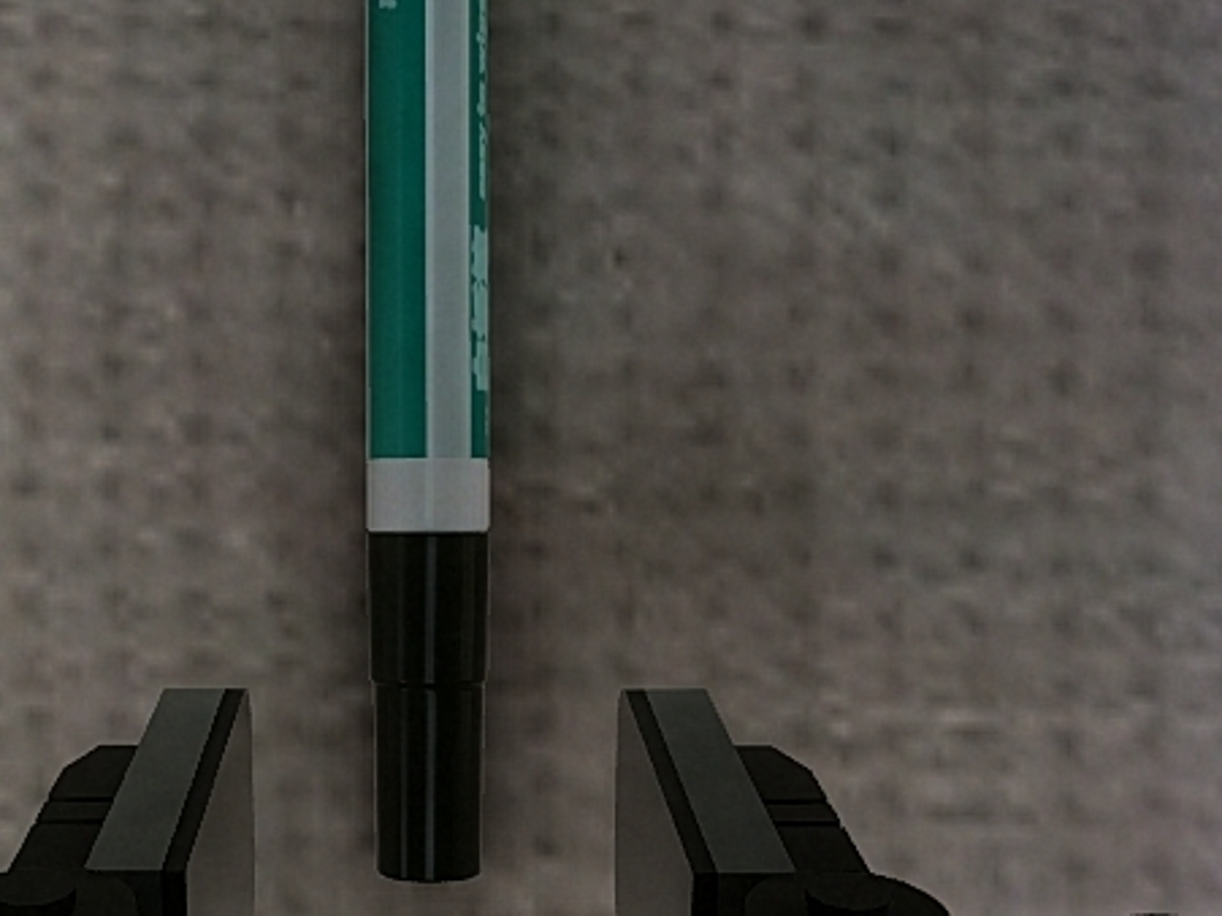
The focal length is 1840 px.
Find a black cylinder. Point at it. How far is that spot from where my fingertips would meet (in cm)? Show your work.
Where the fingertips would meet: at (434, 828), depth ≈ 14.9 cm
Black cylinder: at (440, 594), depth ≈ 23.0 cm
Forward = object depth - fingertip depth = 23.0 - 14.9 = 8.1 cm
Right of the fingertips ≈ 0.3 cm
Down from the fingertips ≈ -1.2 cm
Total distance = √(forward² + right² + down²) = √(8.1² + 0.3² + (-1.2)²) = 8.2 cm
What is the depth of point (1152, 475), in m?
0.24
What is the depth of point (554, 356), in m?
0.25
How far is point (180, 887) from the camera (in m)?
0.12
